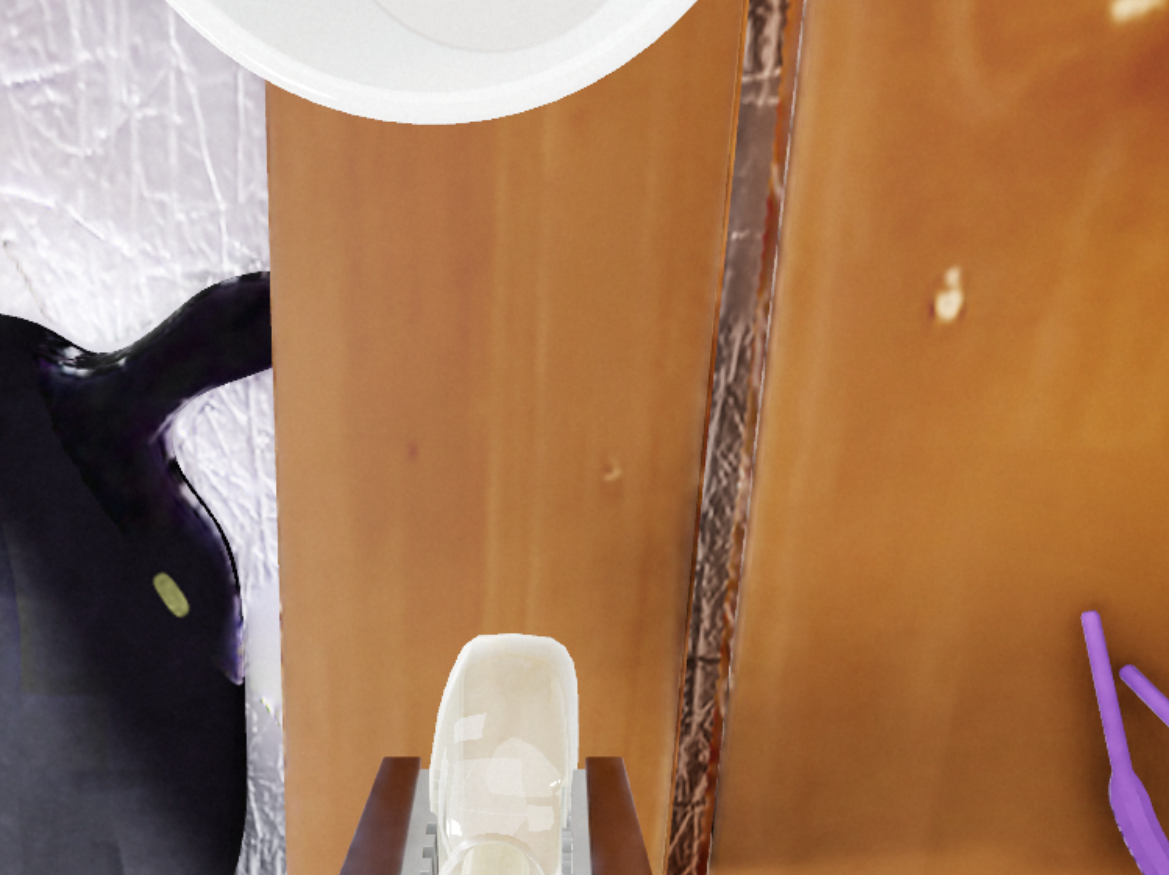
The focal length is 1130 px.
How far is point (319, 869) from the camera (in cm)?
21.6
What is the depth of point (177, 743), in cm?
26.2
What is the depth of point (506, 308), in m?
0.179
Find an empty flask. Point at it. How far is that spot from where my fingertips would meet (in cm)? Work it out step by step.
Where the fingertips would meet: at (503, 848), depth ≈ 14.4 cm
Empty flask: at (493, 813), depth ≈ 13.1 cm
Forward = object depth - fingertip depth = 13.1 - 14.4 = -1.3 cm
Right of the fingertips ≈ -0.1 cm
Down from the fingertips ≈ -0.7 cm
Total distance = sqrt(forward^2 + right^2 + down^2) = sqrt((-1.3)^2 + (-0.1)^2 + (-0.7)^2) = 1.5 cm
